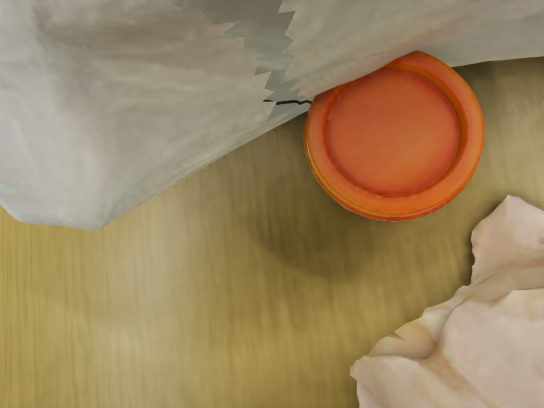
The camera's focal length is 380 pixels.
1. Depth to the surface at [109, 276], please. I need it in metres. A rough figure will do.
Maybe 0.18 metres.
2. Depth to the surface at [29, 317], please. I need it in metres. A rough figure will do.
Maybe 0.18 metres.
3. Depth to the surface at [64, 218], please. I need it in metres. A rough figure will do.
Maybe 0.06 metres.
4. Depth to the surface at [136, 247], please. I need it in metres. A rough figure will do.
Maybe 0.18 metres.
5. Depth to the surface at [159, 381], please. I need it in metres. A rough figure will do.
Maybe 0.17 metres.
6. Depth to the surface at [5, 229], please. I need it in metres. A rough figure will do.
Maybe 0.19 metres.
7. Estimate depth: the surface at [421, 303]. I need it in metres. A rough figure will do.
Roughly 0.16 metres.
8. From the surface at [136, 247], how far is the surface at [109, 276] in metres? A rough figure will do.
Somewhere around 0.02 metres.
